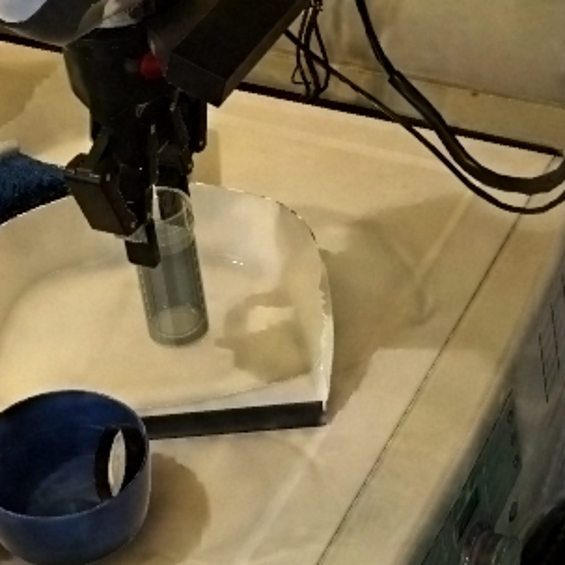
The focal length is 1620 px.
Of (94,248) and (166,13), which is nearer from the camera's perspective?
(166,13)

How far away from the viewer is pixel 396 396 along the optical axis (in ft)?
3.42

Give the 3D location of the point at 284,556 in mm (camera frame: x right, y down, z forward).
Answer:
(1, 160, 942)

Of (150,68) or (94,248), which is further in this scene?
(94,248)

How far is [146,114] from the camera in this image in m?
0.98

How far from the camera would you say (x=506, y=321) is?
109.3 cm

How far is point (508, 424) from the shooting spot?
41.91 inches

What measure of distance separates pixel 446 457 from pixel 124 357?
0.23 m

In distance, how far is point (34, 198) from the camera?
1208 mm

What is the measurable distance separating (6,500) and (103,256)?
9.32 inches

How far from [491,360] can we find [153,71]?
11.79 inches

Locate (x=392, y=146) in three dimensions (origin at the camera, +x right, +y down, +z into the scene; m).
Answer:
(0.085, -0.105, 1.260)

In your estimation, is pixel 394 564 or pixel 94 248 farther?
pixel 94 248

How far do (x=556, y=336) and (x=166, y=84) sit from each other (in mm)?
368

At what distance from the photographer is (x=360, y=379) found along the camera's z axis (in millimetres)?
1057

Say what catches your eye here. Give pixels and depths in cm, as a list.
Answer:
- clear container (159, 286): 105.3 cm

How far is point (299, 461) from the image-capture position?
100.4 centimetres

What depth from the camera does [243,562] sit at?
941mm
